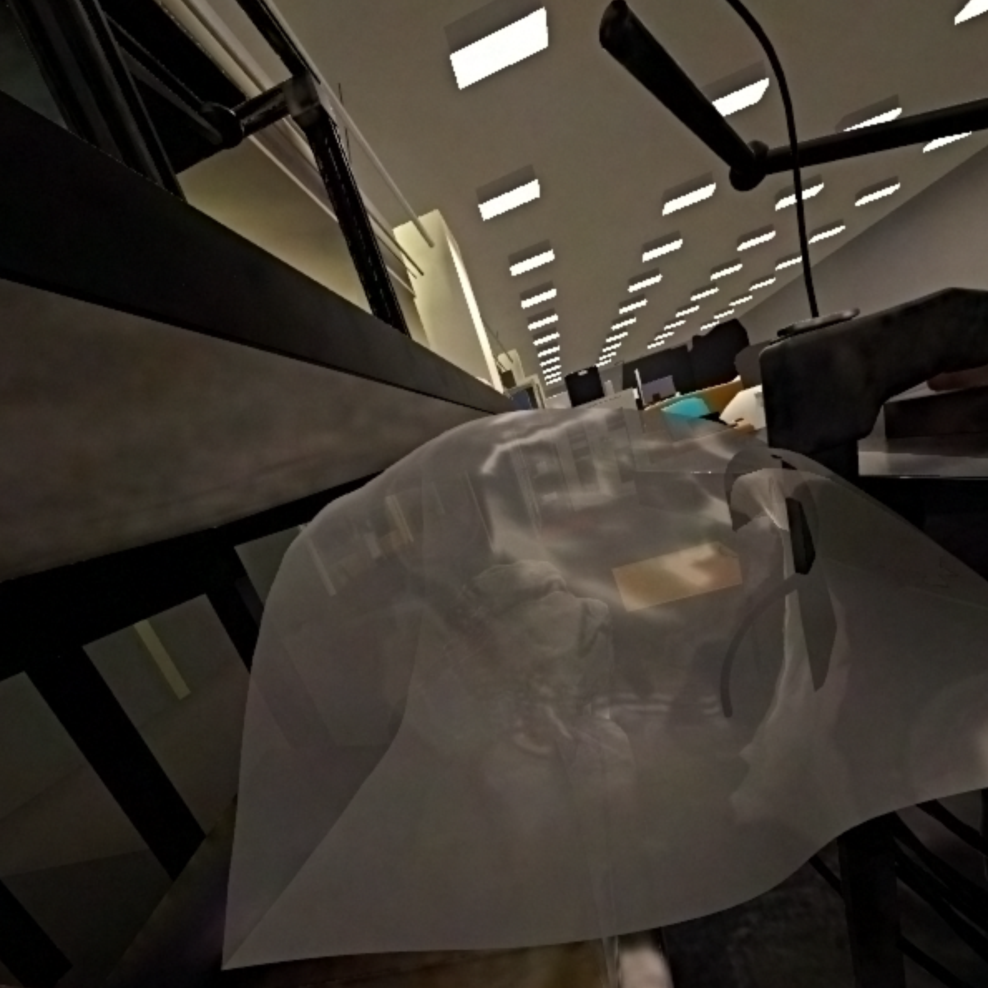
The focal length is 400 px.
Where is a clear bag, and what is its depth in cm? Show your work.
Position in the image: (447, 713)
Opposite edges: (662, 411), (699, 916)
Size in the image = sqrt((699 - 662)^2 + (916 - 411)^2) = 506 px
Real size ≈ 18.9 cm
Depth = focal length * real size / size in the image = 400 * 18.9 / 506 = 14.9 cm
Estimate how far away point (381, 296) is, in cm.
60.0
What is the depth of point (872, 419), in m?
0.104
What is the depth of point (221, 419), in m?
0.156
